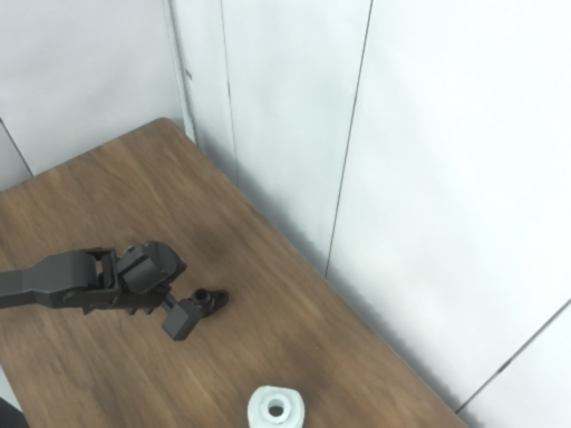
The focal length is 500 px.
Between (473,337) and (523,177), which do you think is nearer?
(523,177)

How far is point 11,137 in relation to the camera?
114.5 cm

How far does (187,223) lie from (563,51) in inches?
32.68

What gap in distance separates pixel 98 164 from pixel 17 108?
0.211 m

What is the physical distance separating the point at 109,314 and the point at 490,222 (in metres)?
0.722

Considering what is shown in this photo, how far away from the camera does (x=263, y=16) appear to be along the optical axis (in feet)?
2.855

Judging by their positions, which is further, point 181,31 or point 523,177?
point 181,31

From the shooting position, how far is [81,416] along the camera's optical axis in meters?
0.860

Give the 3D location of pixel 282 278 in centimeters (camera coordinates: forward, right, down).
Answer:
(103.6, -0.6, 13.4)

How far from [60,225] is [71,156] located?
10.00 inches

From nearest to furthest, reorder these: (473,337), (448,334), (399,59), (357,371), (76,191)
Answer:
(399,59) < (473,337) < (448,334) < (357,371) < (76,191)

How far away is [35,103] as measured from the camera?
1.122 m

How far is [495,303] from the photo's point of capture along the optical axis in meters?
0.709

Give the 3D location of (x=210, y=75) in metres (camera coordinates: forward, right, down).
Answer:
(1.196, -0.182, -0.335)

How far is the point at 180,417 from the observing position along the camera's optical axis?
86.3 cm

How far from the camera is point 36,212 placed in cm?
112.4

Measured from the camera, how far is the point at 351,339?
0.957m
